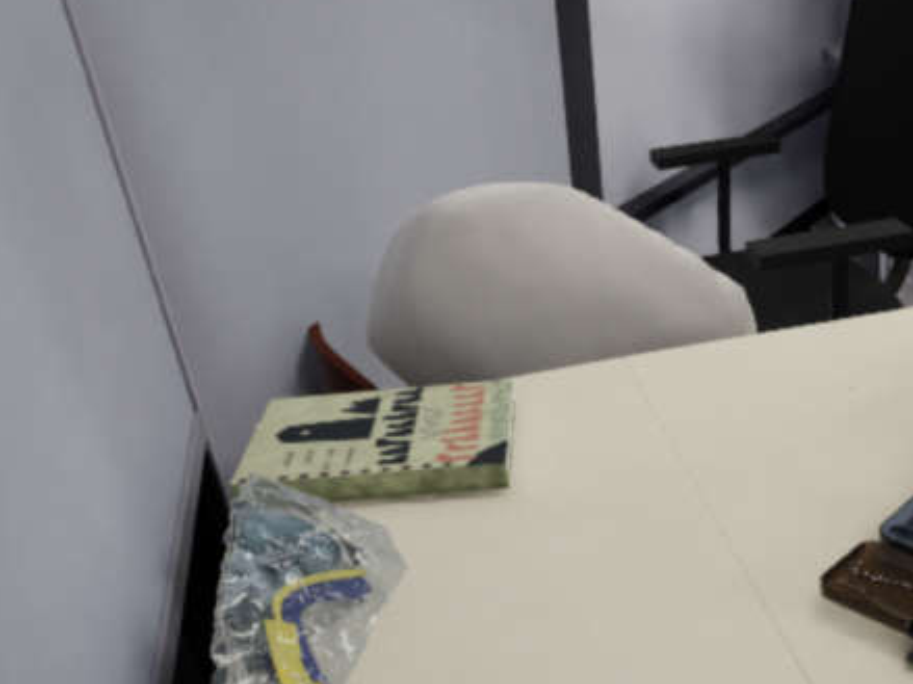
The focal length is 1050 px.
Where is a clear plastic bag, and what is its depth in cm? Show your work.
Location: (285, 603)
Endpoints: (217, 600), (351, 672)
Size in pixels = sqrt((351 - 217)^2 + (672 - 600)^2) = 152 px
Real size: about 11.0 cm
Depth = focal length * real size / size in pixels = 1050 * 11.0 / 152 = 76.0 cm
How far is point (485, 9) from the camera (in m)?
1.679
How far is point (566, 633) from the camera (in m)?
0.803
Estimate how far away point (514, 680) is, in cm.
76.4
